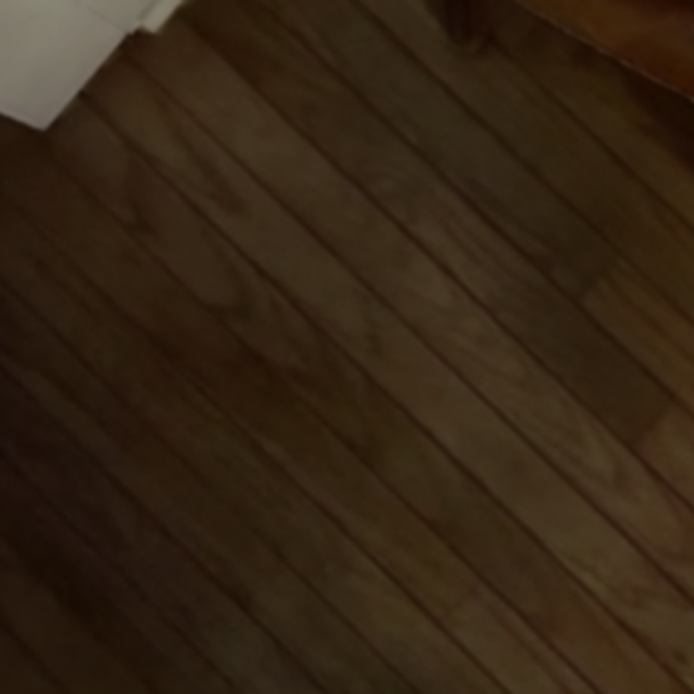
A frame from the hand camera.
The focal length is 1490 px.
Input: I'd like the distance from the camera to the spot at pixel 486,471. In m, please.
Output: 1.3
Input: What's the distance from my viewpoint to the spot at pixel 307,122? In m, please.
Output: 1.3
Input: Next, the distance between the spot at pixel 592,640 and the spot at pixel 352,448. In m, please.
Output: 0.3
